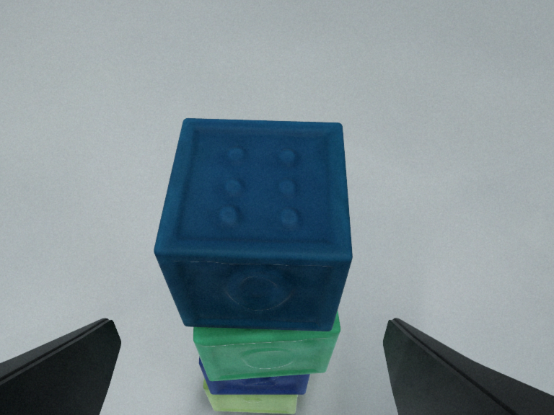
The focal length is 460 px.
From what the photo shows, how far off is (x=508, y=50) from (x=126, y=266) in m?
0.488

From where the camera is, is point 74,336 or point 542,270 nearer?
point 74,336

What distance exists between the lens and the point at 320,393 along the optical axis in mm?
307

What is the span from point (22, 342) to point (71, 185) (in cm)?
14.5

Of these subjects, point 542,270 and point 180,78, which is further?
point 180,78

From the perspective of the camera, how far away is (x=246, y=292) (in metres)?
0.144

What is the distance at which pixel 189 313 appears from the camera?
0.505ft

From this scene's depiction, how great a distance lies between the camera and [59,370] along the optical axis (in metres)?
0.093

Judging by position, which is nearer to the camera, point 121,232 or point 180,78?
point 121,232

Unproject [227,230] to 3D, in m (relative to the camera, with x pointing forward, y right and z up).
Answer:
(0.129, -0.014, -0.007)

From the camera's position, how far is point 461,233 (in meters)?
0.384

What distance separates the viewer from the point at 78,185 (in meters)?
0.413

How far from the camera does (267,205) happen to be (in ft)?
0.441

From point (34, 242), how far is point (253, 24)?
362 mm

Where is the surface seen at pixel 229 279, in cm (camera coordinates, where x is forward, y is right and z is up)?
(13.5, -1.4, -2.1)

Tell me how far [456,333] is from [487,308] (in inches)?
1.31

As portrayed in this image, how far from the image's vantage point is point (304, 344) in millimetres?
175
